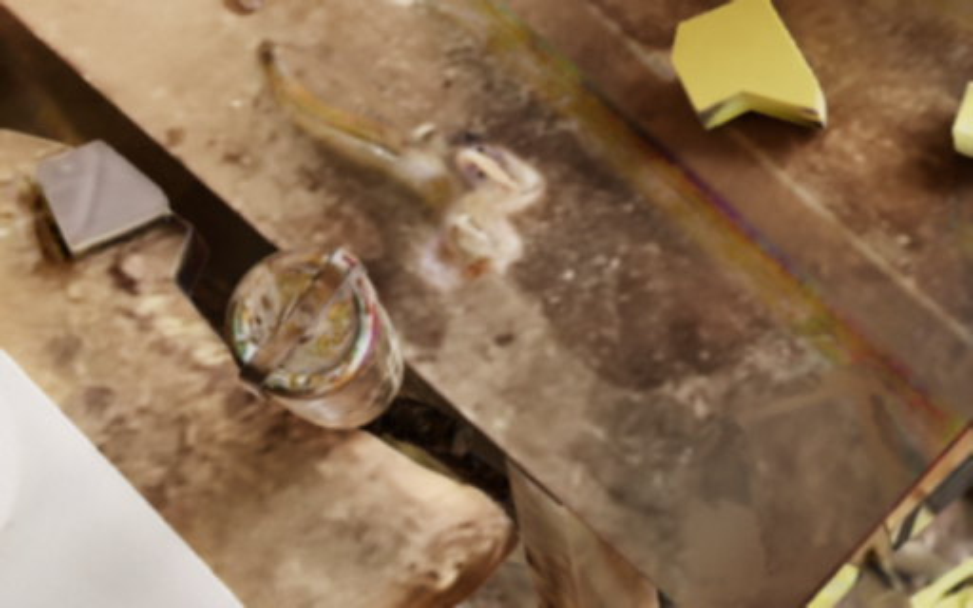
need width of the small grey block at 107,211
Approximately 6.6 cm

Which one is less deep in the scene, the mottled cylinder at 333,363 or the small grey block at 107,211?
The mottled cylinder

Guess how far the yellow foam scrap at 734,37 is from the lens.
Approximately 104.3 cm

